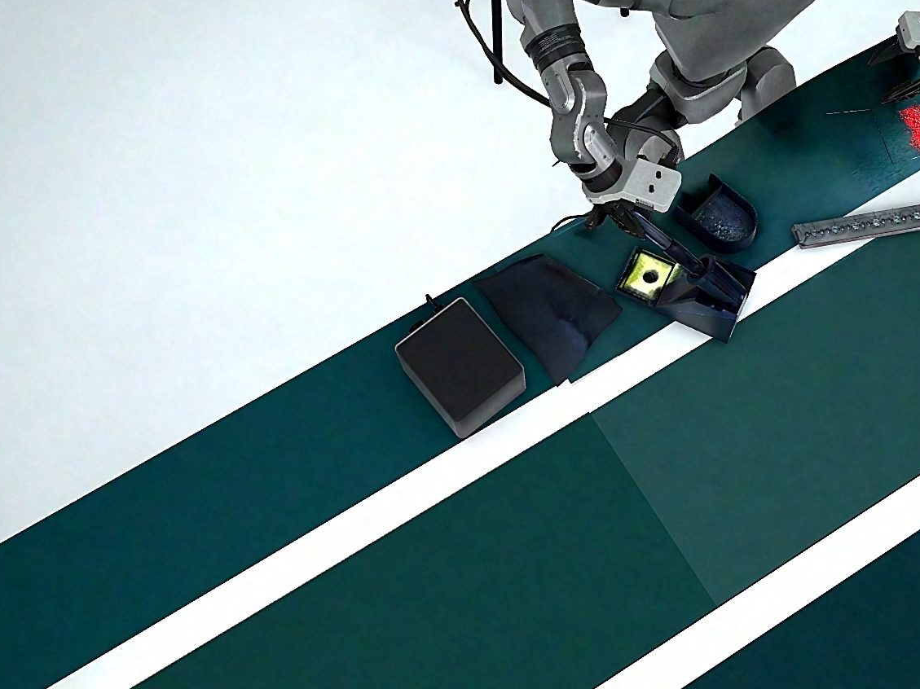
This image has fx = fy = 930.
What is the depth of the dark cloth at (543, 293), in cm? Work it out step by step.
True span ≈ 16.4 cm
Edge pixels: (516, 261), (589, 347)
Span in the image = √((589 − 516)² + (347 − 261)²) = 113 px
Depth = focal length × true span ÷ span in the image = 930 × 16.4 ÷ 113 = 135.0 cm
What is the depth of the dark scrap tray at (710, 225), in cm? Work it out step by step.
True span ≈ 8.5 cm
Edge pixels: (700, 240), (739, 194)
Span in the image = √((739 − 700)² + (240 − 194)²) = 60 px
Depth = focal length × true span ÷ span in the image = 930 × 8.5 ÷ 60 = 131.8 cm
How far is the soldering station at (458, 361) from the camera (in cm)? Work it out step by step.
True span ≈ 15.3 cm
Edge pixels: (426, 322), (498, 411)
Span in the image = √((498 − 426)² + (411 − 322)²) = 114 px
Depth = focal length × true span ÷ span in the image = 930 × 15.3 ÷ 114 = 124.8 cm
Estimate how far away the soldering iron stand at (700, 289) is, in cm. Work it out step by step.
True span ≈ 17.6 cm
Edge pixels: (629, 258), (743, 309)
Span in the image = √((743 − 629)² + (309 − 258)²) = 125 px
Depth = focal length × true span ÷ span in the image = 930 × 17.6 ÷ 125 = 130.9 cm
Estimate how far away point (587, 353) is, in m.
1.284
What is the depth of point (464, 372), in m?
1.183
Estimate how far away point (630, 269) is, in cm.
131.9
